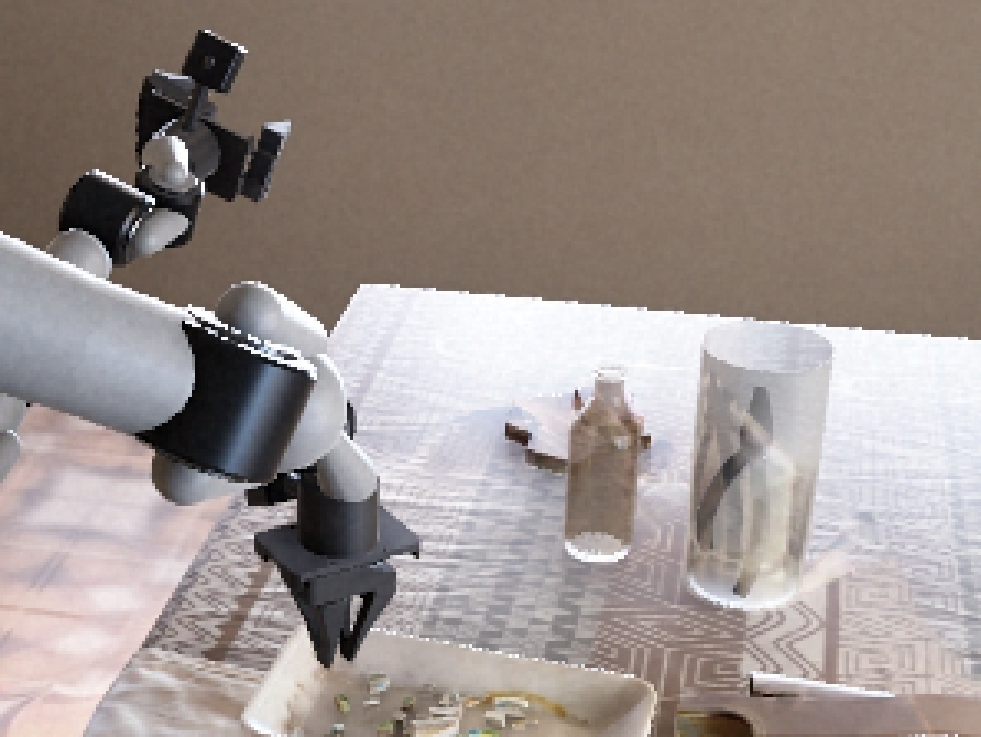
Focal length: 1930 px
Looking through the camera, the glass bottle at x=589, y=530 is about 1.59 metres away.
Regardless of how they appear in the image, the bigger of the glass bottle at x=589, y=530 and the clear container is the clear container.
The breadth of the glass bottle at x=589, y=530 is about 0.06 metres.
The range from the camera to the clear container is 1.45 metres.
